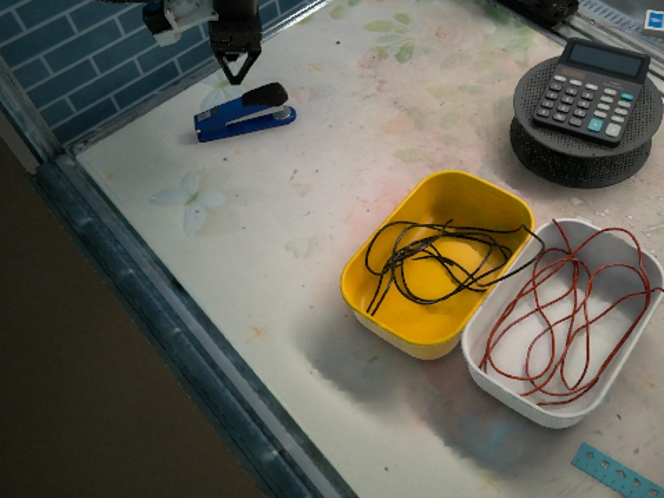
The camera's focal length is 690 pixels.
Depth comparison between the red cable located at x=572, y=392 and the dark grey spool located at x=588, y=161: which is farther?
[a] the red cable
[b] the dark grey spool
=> [b]
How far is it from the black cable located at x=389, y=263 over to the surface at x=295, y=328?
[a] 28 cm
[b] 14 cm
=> [b]
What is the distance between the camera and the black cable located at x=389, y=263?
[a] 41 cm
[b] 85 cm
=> [b]
